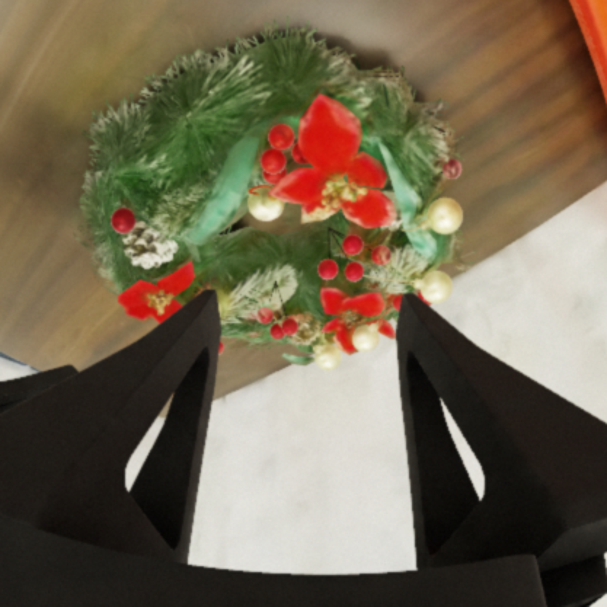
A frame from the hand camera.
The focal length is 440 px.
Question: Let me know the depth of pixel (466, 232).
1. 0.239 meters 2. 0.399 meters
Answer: 2. 0.399 meters

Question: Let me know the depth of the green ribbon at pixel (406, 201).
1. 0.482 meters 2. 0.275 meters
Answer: 2. 0.275 meters

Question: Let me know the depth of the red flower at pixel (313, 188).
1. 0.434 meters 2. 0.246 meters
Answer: 2. 0.246 meters

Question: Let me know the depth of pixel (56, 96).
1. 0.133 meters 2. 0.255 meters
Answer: 2. 0.255 meters

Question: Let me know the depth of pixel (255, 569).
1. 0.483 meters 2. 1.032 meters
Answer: 1. 0.483 meters

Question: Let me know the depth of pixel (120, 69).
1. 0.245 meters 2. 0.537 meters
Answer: 1. 0.245 meters

